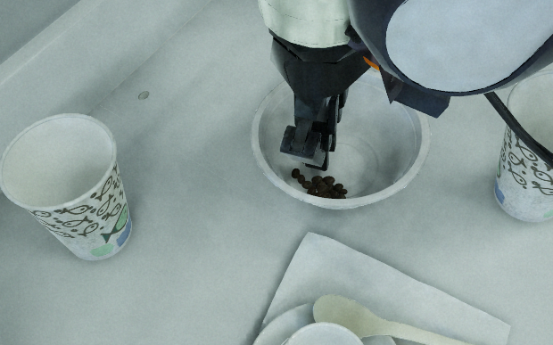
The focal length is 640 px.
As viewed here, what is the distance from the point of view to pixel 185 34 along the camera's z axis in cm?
70.7

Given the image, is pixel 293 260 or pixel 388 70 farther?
pixel 293 260

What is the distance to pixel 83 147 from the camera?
52.9cm

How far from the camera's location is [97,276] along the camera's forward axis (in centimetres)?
54.6

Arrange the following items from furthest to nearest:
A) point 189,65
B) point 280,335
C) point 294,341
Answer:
point 189,65, point 280,335, point 294,341

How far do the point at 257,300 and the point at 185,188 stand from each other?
132 millimetres

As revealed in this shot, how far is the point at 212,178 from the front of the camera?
597mm

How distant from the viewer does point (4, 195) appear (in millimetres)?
599

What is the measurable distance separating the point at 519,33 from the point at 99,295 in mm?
403

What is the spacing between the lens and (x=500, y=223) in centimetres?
55.3

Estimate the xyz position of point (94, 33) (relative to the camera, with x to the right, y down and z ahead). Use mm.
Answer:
(-172, -132, 604)

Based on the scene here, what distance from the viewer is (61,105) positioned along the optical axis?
61.4 centimetres

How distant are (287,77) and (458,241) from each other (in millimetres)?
210

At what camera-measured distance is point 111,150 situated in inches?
20.00

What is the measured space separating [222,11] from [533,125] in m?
0.365

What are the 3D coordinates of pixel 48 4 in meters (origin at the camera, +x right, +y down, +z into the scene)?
(-0.201, -0.149, 0.562)

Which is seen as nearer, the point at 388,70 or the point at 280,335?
the point at 388,70

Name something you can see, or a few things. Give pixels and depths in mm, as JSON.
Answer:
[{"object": "paper cup", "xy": [70, 151], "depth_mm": 531}]
